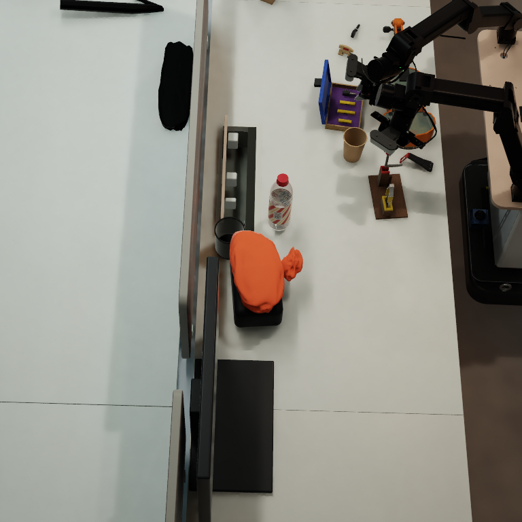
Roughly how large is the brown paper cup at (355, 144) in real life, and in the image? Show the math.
Physical size ~ 10.7 cm
Edges: (355, 127), (355, 162)
Apparent size = 162 - 127 = 35 px
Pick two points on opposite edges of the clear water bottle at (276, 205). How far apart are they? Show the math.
Physical size ~ 6.4 cm
Edges: (268, 205), (291, 207)
Apparent size = sqrt((291 - 268)**2 + (207 - 205)**2) = 23 px
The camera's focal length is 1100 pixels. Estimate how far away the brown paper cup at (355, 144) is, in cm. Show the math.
Depth = focal length * physical size / apparent size = 1100 * 10.7 / 35 = 336.3 cm
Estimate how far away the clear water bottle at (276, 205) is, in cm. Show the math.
Depth = focal length * physical size / apparent size = 1100 * 6.4 / 23 = 306.1 cm
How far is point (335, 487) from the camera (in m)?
2.75
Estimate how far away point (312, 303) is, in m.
3.01
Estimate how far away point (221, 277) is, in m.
3.04
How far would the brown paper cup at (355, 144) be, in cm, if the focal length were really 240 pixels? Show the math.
Depth = focal length * physical size / apparent size = 240 * 10.7 / 35 = 73.4 cm
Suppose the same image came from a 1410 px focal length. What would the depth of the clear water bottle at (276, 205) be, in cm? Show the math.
Depth = focal length * physical size / apparent size = 1410 * 6.4 / 23 = 392.3 cm
